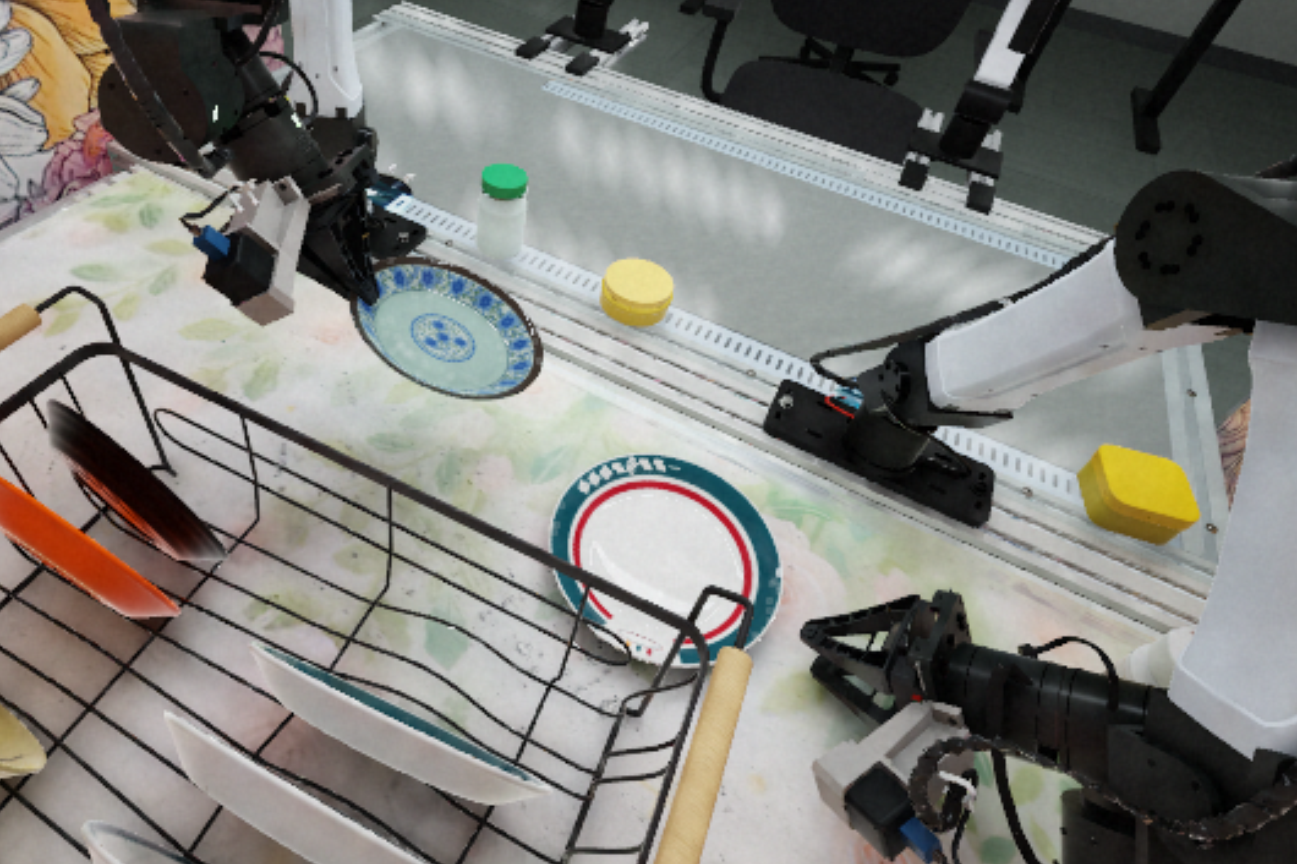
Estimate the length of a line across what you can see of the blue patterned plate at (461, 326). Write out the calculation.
Physical span ≈ 13.6 cm
Edges: (379, 295), (538, 375)
Span in the image = sqrt((538 - 379)^2 + (375 - 295)^2) = 178 px
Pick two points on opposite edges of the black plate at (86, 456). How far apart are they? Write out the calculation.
Physical span ≈ 13.1 cm
Edges: (49, 420), (212, 560)
Span in the image = sqrt((212 - 49)^2 + (560 - 420)^2) = 215 px
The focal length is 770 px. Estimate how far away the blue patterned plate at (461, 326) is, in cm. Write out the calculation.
Depth = focal length * physical span / span in the image = 770 * 13.6 / 178 = 58.8 cm
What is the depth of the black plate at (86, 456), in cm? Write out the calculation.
Depth = focal length * physical span / span in the image = 770 * 13.1 / 215 = 46.9 cm
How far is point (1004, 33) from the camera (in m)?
1.059
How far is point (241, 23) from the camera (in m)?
0.452
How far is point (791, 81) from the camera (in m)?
1.932
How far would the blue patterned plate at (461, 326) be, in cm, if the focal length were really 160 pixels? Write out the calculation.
Depth = focal length * physical span / span in the image = 160 * 13.6 / 178 = 12.2 cm
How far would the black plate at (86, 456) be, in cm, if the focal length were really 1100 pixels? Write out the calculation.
Depth = focal length * physical span / span in the image = 1100 * 13.1 / 215 = 67.0 cm
